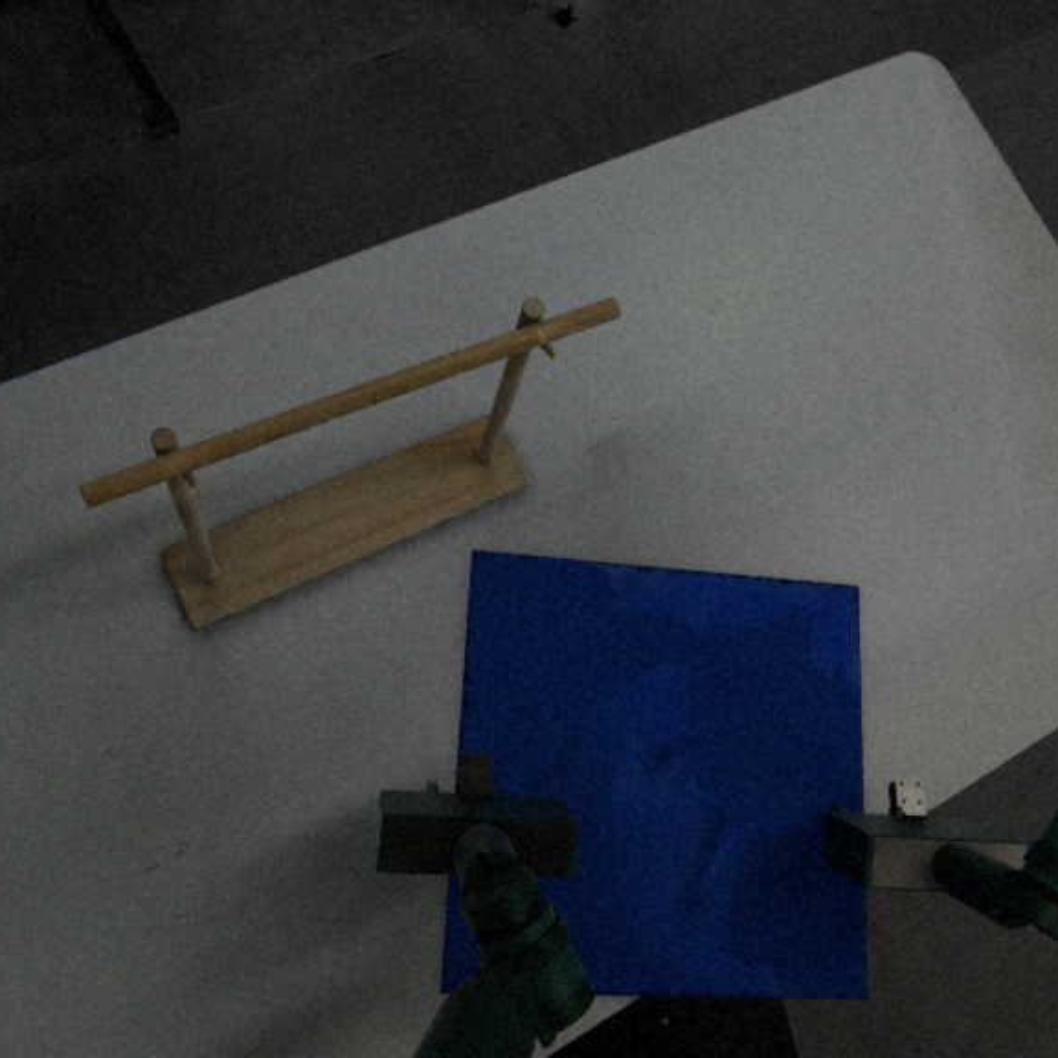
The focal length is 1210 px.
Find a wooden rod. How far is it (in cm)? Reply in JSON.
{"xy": [283, 419], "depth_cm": 76.6}
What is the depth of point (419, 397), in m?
1.194
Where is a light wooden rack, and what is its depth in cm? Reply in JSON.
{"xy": [256, 561], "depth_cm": 110.0}
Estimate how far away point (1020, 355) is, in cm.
137.6
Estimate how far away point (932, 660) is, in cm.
124.7
